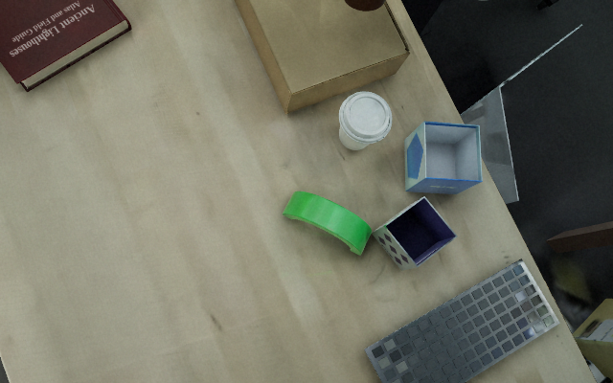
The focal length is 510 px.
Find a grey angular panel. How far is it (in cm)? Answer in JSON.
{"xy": [493, 144], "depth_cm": 145.2}
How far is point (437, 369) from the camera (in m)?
0.777
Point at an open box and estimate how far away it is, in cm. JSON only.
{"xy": [422, 232], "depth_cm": 84.0}
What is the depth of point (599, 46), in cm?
203.4
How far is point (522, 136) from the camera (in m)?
1.898
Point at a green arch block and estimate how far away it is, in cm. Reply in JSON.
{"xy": [334, 219], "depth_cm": 75.3}
